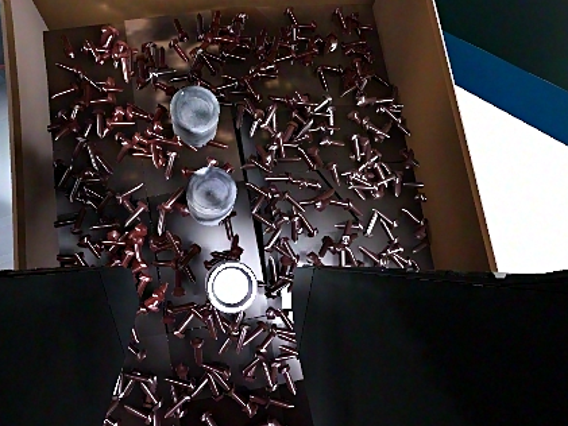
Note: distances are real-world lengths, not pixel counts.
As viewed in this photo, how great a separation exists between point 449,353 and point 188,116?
12.4 cm

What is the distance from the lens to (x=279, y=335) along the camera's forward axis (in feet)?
0.470

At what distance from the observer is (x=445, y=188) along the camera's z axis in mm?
156

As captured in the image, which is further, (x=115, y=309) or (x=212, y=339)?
(x=212, y=339)

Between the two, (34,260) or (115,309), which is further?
(34,260)

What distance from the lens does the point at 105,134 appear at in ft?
0.461

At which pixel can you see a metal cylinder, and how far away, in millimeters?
[189,117], 133 millimeters

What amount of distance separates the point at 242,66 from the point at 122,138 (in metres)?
0.060

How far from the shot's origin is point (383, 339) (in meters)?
0.038

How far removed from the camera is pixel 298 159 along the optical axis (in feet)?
0.496

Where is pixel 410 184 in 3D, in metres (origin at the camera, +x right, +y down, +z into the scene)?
(0.055, -0.013, 0.171)

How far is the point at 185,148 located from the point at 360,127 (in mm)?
78

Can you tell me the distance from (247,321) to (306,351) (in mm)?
77

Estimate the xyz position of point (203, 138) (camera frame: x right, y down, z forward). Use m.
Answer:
(-0.031, -0.028, 0.136)

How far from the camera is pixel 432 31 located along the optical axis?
0.483ft

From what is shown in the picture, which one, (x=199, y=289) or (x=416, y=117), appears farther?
(x=416, y=117)

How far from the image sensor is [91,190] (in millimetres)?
135

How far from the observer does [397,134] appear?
0.580ft
